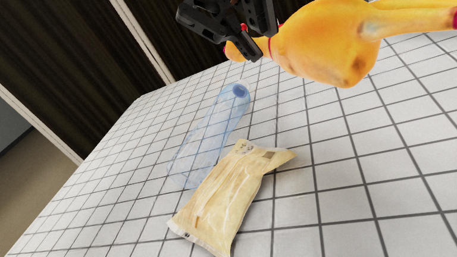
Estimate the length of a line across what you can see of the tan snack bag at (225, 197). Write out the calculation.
True size ≈ 14.2 cm
Edges: (195, 243), (259, 146)
Apparent size = √((259 − 195)² + (243 − 146)²) = 116 px
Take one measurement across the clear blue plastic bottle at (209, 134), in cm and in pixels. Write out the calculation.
True size ≈ 5.2 cm
Edges: (197, 125), (224, 145)
Apparent size = √((224 − 197)² + (145 − 125)²) = 34 px
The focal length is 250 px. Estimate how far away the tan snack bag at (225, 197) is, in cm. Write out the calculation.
Distance from the camera = focal length × true size / apparent size = 250 × 14.2 / 116 = 30.6 cm
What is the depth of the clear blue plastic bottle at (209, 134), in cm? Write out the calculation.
Distance from the camera = focal length × true size / apparent size = 250 × 5.2 / 34 = 38.2 cm
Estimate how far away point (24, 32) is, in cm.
86.9
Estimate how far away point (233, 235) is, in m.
0.259
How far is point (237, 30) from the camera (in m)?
0.295
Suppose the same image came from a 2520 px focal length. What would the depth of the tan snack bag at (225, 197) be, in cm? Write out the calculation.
Distance from the camera = focal length × true size / apparent size = 2520 × 14.2 / 116 = 308.5 cm
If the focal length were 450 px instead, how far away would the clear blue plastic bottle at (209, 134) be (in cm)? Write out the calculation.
Distance from the camera = focal length × true size / apparent size = 450 × 5.2 / 34 = 68.8 cm
